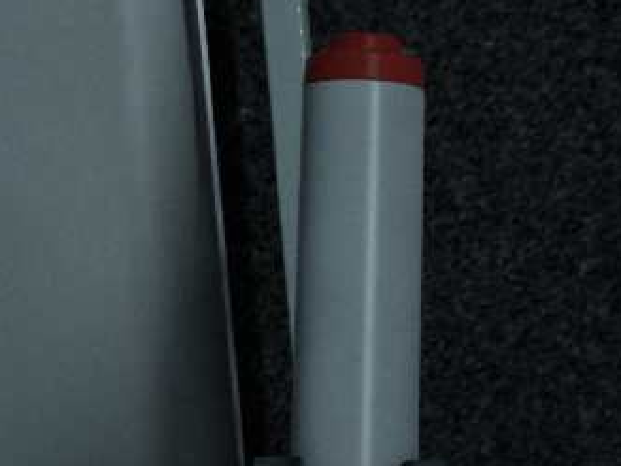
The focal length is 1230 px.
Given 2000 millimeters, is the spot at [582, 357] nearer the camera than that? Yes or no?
yes

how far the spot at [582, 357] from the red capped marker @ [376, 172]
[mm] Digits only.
776

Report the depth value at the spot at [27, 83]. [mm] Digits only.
276

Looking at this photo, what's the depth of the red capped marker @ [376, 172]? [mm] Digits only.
169

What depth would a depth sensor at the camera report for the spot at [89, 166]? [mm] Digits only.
274

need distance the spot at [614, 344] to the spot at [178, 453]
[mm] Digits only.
682

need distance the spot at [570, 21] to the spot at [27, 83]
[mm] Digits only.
677

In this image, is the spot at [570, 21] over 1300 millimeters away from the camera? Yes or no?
no

